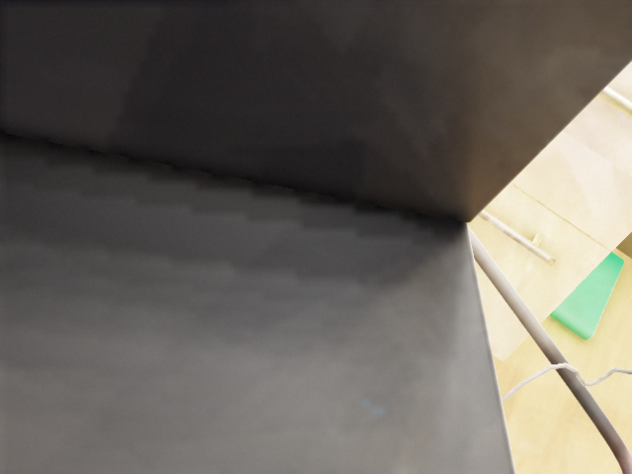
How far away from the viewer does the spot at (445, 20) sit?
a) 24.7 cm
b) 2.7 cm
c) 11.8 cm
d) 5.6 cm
a
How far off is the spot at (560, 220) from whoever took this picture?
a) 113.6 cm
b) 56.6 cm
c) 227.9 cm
a
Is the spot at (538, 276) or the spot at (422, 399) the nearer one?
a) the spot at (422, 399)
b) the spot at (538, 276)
a
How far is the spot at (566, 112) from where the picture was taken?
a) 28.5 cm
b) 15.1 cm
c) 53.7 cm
a
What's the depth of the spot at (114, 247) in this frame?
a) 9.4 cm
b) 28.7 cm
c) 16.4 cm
b
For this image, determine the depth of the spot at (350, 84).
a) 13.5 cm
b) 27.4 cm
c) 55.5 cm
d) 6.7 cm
b
